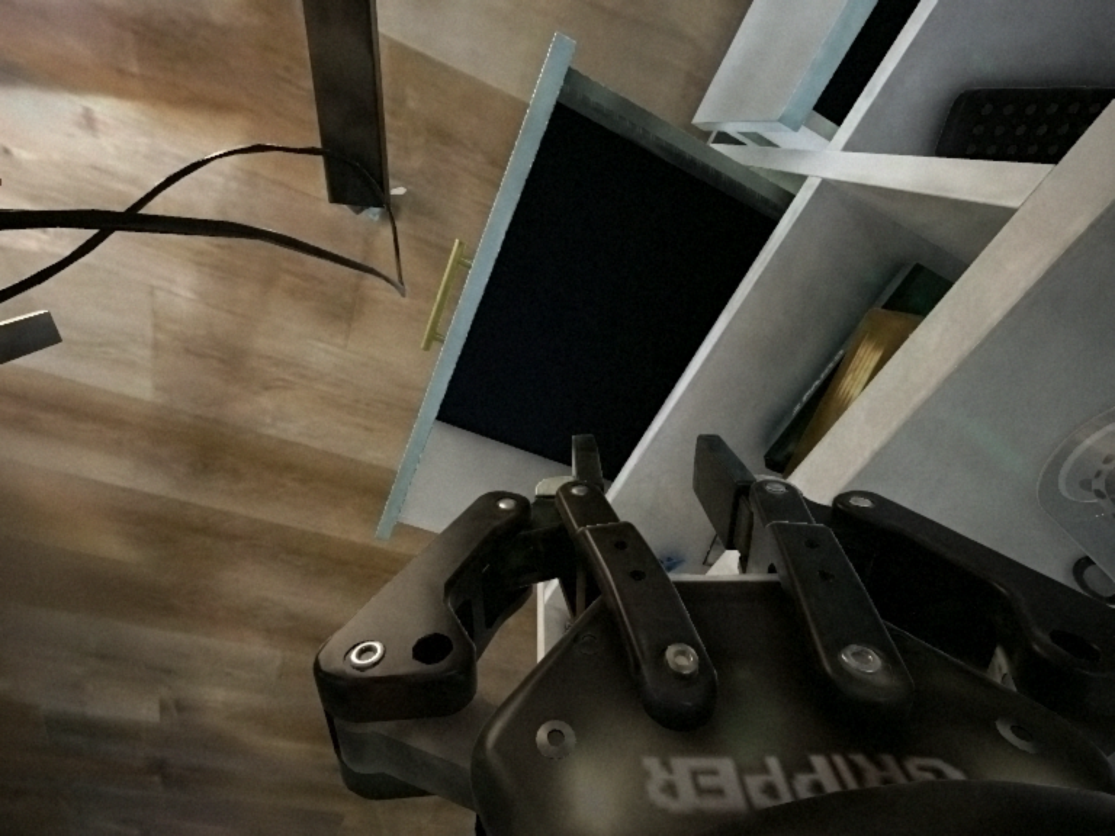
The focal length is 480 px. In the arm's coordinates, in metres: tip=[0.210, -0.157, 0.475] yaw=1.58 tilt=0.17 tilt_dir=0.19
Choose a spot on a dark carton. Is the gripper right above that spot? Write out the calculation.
Dark carton: pixel (786, 440)
Where the gripper would land: (565, 221)
Offset right in the image ≈ 0.188 m
Offset up in the image ≈ -0.141 m
Image right, in the arm's axes = (cos(yaw), sin(yaw)) = (cos(1.58), sin(1.58)) = (-0.009, 1.000)
Image up, in the arm's axes = (-sin(yaw), cos(yaw)) = (-1.000, -0.009)
Move = offset right × image right + offset up × image up = 0.188 × (-0.009, 1.000) + (-0.141) × (-1.000, -0.009) = (0.139, 0.189) m
Goal = tip + move = (0.210, -0.157) + (0.139, 0.189) = (0.349, 0.032) m
Length of the move = √(0.139² + 0.189²) = 0.235 m
Lined up (within 0.02 m)? 0.235 ≥ 0.02, so no
